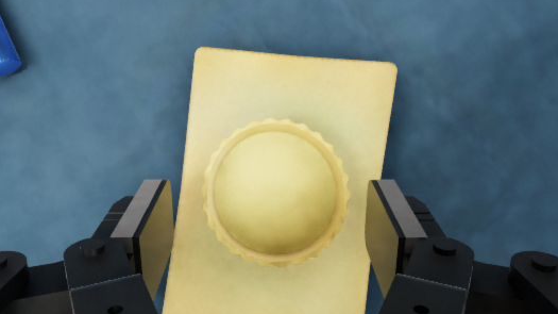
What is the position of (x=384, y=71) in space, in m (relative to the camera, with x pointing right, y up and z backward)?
(0.036, 0.030, -0.187)

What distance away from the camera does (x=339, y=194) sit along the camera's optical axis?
177mm

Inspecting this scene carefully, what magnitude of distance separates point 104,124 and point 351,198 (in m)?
0.10

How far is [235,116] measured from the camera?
0.18 metres

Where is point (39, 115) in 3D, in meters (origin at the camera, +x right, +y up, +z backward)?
(-0.094, 0.016, -0.210)

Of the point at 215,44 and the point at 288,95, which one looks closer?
the point at 288,95

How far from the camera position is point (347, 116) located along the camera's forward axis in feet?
0.61

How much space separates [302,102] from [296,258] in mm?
53

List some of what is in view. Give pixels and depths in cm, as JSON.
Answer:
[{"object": "round yellow container", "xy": [267, 187], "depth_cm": 18.2}]

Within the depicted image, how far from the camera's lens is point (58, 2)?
0.701 ft

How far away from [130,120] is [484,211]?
0.467ft

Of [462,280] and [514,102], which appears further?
[514,102]

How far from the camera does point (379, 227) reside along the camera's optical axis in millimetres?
141

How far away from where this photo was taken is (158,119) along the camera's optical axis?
211mm

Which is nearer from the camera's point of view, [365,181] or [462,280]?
[462,280]

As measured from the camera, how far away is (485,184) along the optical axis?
8.34 inches

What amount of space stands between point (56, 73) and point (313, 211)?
0.378ft

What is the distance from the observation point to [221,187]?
0.597 feet
